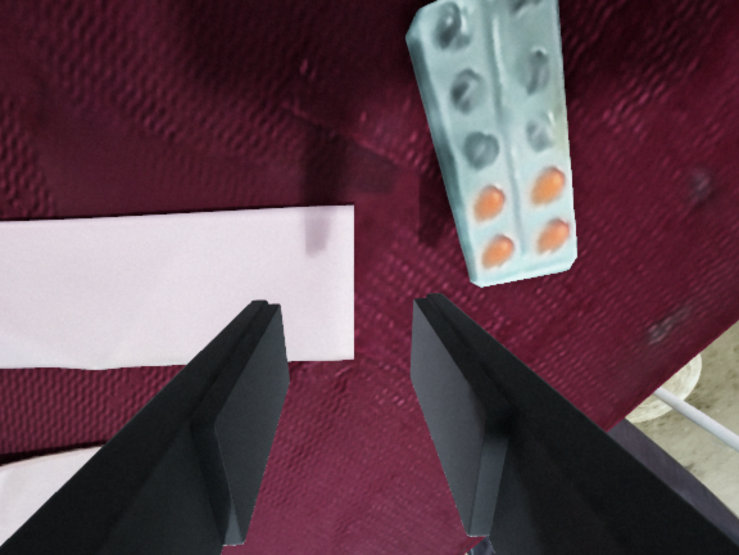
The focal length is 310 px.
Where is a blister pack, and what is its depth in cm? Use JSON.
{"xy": [485, 53], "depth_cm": 8.8}
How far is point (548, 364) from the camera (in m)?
0.128
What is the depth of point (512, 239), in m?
0.106
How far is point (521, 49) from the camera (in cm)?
8.7
